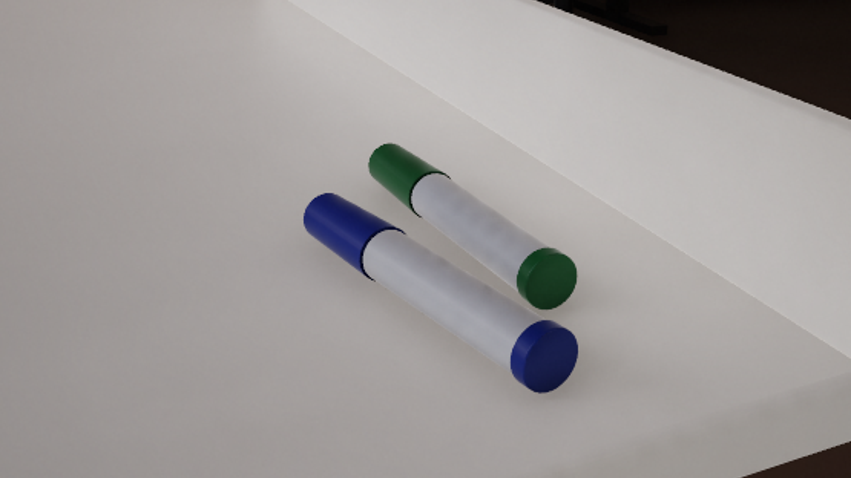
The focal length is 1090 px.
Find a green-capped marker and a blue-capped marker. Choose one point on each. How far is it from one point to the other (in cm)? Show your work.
Green-capped marker: pixel (431, 201), depth ~ 39.2 cm
Blue-capped marker: pixel (531, 353), depth ~ 28.7 cm
Gap in the image plane ~ 5.4 cm
Depth gap = 39.2 - 28.7 = 10.5 cm
Total distance = sqrt(gap in the image plane**2 + depth gap**2) = sqrt(5.4**2 + 10.5**2) = 11.8 cm
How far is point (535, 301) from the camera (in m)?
0.339
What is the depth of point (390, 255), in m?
0.341
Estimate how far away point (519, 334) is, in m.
0.293
